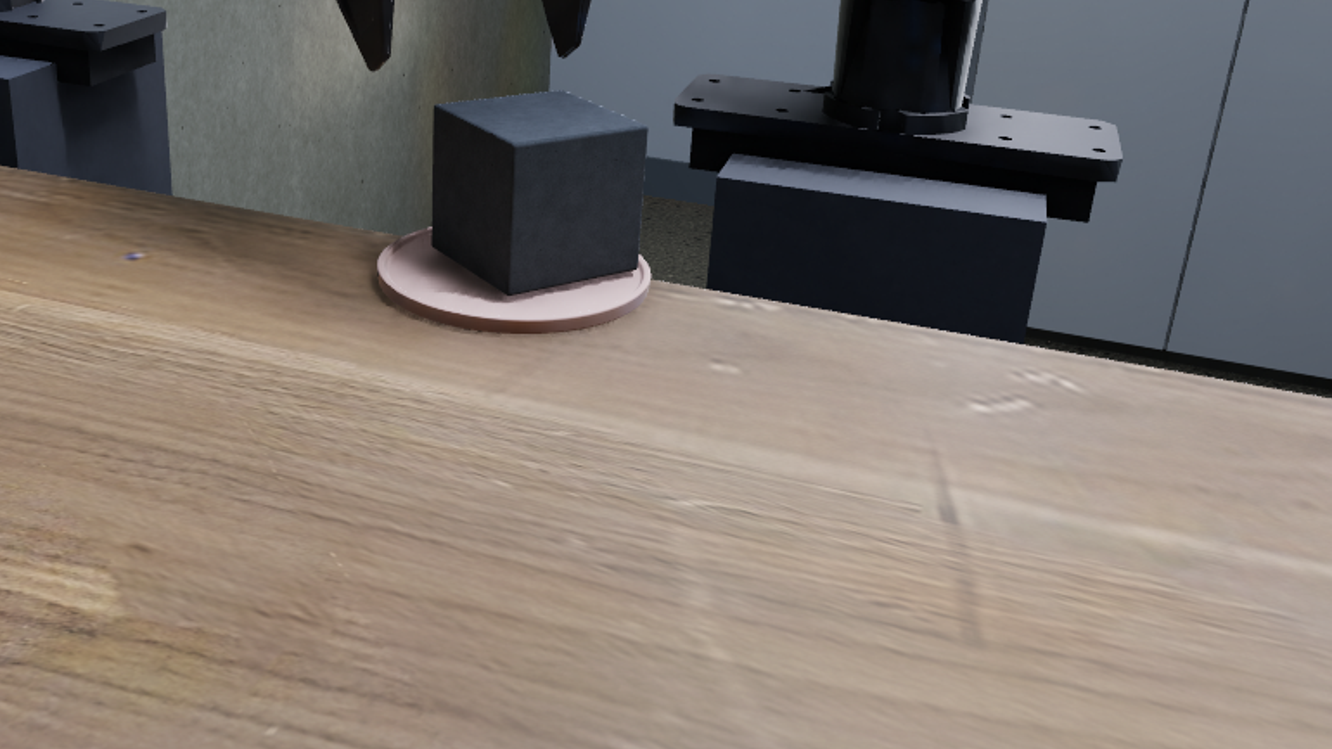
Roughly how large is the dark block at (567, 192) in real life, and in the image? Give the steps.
True span ≈ 7.3 cm
Edges: (432, 191), (643, 194)
Apparent span = sqrt((643 - 432)^2 + (194 - 191)^2) = 211 px
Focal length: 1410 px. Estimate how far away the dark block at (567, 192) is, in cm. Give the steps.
Distance from the camera = focal length * true span / apparent span = 1410 * 7.3 / 211 = 48.8 cm
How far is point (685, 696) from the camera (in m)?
0.288
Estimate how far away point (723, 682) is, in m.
0.293
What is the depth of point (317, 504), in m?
0.348
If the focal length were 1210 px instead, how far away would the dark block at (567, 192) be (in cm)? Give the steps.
Distance from the camera = focal length * true span / apparent span = 1210 * 7.3 / 211 = 41.9 cm
